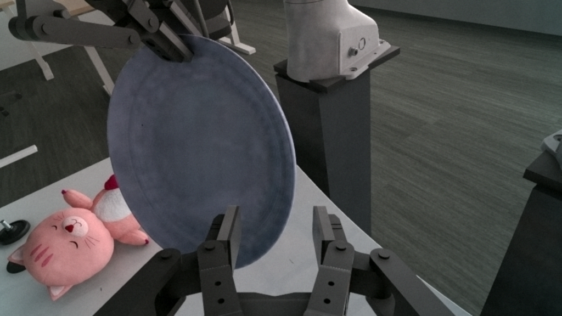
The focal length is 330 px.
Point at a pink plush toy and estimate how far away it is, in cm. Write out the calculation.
Pixel: (85, 243)
Opposite edges: (57, 211), (95, 273)
Size in pixels = √((95 − 57)² + (273 − 211)²) = 73 px
Physical size ≈ 11.0 cm
Distance = focal length × physical size / size in pixels = 330 × 11.0 / 73 = 49.7 cm
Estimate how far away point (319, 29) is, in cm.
58.8
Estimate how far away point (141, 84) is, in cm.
29.2
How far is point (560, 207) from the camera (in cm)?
35.7
